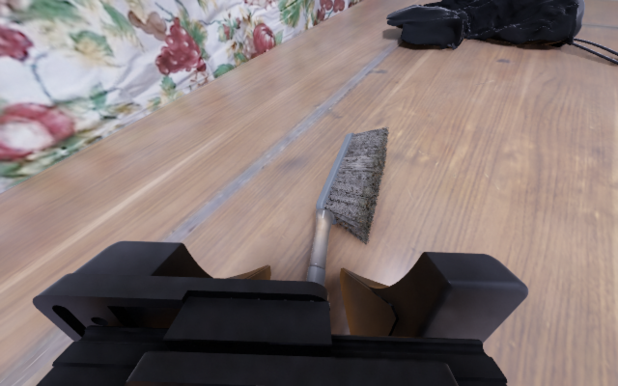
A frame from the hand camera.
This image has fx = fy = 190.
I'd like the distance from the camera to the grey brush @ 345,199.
7.1 inches.
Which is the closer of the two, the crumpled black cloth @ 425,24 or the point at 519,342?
The point at 519,342.
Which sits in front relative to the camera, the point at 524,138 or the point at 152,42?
The point at 524,138.
